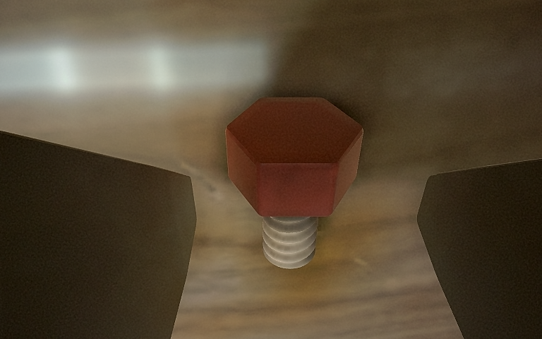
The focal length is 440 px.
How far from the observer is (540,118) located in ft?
0.307

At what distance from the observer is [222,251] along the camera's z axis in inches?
4.23

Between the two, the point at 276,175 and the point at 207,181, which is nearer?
the point at 276,175

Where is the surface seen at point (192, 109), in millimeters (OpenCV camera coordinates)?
(-16, -12, 92)

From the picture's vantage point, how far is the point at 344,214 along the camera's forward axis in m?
0.103

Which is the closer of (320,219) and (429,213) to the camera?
(429,213)

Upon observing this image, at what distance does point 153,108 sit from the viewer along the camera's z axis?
92mm

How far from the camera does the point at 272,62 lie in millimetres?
88

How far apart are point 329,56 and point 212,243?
51mm

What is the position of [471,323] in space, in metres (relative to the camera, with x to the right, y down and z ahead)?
(0.030, 0.023, 0.066)

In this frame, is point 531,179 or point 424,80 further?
point 424,80

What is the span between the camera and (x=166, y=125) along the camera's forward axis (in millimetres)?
93

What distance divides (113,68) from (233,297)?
0.063 metres

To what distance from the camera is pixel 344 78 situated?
9.0 cm

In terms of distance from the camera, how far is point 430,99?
3.60 inches

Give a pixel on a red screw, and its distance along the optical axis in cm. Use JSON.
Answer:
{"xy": [269, 160], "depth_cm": 7.1}

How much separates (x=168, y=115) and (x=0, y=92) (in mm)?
34
